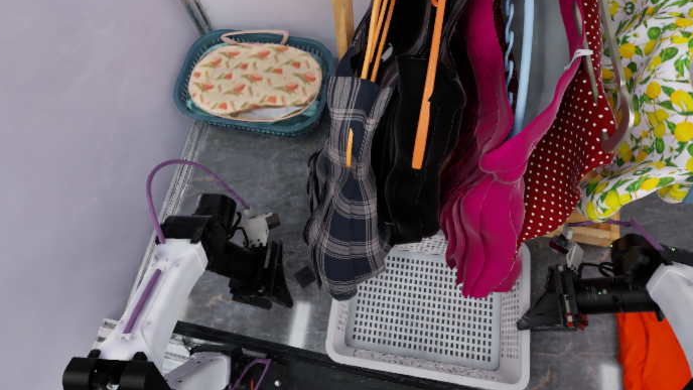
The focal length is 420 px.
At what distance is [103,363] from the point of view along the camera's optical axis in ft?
1.506

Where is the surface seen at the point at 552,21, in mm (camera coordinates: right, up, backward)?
(286, 241, -593)

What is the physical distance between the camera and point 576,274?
731 mm

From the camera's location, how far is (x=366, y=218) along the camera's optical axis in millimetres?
646

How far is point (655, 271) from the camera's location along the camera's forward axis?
0.582 m

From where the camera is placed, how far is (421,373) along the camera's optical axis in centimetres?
72.8

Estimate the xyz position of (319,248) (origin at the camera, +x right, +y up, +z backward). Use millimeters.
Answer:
(-44, -86, -689)

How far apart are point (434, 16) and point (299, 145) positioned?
0.432 meters

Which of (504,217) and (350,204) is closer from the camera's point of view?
(504,217)

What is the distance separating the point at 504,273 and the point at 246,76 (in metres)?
0.697

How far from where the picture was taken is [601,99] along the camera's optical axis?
503mm

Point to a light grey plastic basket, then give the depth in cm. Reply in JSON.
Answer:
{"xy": [512, 378], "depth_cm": 73.7}

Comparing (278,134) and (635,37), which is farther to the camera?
(278,134)

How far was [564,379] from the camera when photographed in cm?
80.6

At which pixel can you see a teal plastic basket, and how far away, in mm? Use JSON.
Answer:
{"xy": [214, 33], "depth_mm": 1037}

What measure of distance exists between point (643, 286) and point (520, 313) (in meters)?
0.206

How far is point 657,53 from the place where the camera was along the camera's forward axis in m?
0.572

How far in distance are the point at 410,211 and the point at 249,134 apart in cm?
50.9

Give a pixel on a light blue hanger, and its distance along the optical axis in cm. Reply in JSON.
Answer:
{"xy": [530, 16], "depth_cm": 49.3}

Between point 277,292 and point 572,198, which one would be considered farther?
point 277,292
